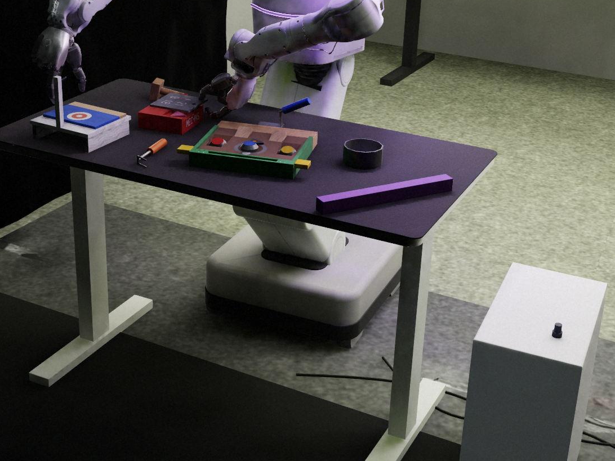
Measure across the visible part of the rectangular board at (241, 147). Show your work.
True size ≈ 27.6 cm
Edges: (197, 142), (308, 156)
Apparent size = √((308 - 197)² + (156 - 142)²) = 112 px
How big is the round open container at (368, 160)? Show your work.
True size ≈ 9.7 cm
Edges: (343, 152), (382, 155)
Apparent size = √((382 - 343)² + (155 - 152)²) = 39 px
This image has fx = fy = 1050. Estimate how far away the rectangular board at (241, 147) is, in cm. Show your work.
Depth = focal length × true size / apparent size = 1050 × 27.6 / 112 = 258.8 cm
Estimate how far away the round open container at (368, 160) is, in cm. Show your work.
Depth = focal length × true size / apparent size = 1050 × 9.7 / 39 = 261.2 cm
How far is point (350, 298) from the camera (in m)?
3.149
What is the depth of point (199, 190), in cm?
245.7
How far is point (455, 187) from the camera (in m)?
2.514
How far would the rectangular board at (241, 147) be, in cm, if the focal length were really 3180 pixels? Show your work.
Depth = focal length × true size / apparent size = 3180 × 27.6 / 112 = 783.6 cm
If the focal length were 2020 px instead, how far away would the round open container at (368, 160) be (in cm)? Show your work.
Depth = focal length × true size / apparent size = 2020 × 9.7 / 39 = 502.4 cm
